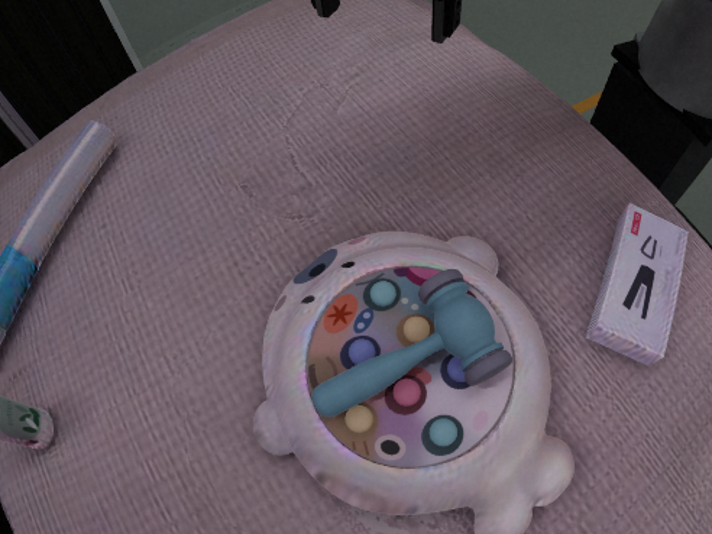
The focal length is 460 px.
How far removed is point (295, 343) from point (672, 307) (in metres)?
0.293

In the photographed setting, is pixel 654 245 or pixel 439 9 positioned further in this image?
pixel 654 245

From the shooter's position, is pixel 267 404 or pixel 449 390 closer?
pixel 449 390

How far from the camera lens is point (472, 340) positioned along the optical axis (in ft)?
0.854

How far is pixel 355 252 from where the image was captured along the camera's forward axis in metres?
0.353

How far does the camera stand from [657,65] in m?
0.420

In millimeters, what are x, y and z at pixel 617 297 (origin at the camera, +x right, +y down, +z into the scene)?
(201, 21, 317)

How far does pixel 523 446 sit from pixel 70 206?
0.490 meters

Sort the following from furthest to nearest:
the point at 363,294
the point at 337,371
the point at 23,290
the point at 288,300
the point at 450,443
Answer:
the point at 23,290, the point at 288,300, the point at 363,294, the point at 337,371, the point at 450,443

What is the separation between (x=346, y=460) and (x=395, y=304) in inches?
4.29

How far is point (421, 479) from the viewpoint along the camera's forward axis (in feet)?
0.849

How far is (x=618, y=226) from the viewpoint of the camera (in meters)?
0.365

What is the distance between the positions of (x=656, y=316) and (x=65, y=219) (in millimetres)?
578

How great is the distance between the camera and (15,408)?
1.006 ft

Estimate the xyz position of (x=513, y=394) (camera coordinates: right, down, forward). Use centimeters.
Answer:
(10.0, 8.1, 27.4)

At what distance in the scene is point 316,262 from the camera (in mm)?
358

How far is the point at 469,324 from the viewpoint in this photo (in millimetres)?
261
